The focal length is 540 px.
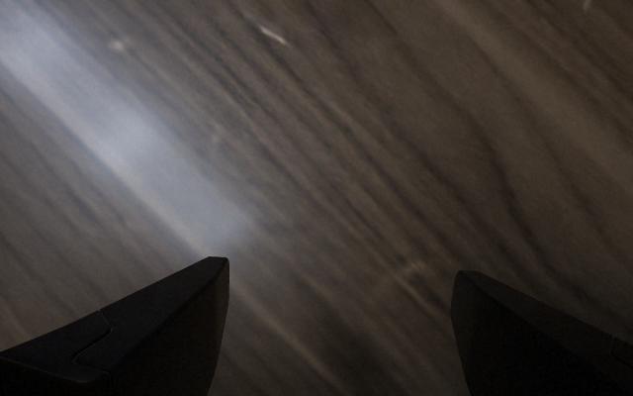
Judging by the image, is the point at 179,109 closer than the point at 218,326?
No

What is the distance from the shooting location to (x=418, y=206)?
163mm

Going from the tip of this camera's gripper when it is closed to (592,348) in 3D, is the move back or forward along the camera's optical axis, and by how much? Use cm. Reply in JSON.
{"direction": "back", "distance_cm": 4.0}

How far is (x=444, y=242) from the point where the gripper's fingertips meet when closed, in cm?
6.4

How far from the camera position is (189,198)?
15.9cm

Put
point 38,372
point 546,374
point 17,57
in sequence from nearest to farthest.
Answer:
point 38,372 → point 546,374 → point 17,57

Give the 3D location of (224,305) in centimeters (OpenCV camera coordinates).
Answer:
(-1.8, 2.0, 10.2)

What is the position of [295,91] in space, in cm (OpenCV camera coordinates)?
(-0.6, -3.2, 16.2)

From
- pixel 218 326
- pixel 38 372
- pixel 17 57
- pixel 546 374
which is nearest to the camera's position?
pixel 38 372

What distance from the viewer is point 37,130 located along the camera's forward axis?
15.8 centimetres

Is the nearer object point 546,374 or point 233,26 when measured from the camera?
point 546,374

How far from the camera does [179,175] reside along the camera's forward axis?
0.523 ft

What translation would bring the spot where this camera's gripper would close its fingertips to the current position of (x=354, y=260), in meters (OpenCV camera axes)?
(0.006, 0.000, 0.053)

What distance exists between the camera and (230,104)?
0.161m

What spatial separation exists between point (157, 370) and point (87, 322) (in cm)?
1.1

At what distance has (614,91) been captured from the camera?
16.8 cm

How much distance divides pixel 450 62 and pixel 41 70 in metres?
0.123

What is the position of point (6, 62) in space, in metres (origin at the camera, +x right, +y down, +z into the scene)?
(-0.091, -0.040, 0.158)

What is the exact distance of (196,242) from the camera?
0.159 metres

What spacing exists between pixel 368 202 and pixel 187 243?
5.5cm

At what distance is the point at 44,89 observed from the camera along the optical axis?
158 mm

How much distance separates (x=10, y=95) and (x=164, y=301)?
11.4 centimetres

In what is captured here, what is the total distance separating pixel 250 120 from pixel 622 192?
0.384ft

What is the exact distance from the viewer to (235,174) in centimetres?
16.0

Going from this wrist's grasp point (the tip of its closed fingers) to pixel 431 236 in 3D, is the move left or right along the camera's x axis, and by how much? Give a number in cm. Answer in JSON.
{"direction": "right", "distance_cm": 3.0}

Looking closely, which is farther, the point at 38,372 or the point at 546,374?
the point at 546,374

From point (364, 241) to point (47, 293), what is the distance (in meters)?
0.094
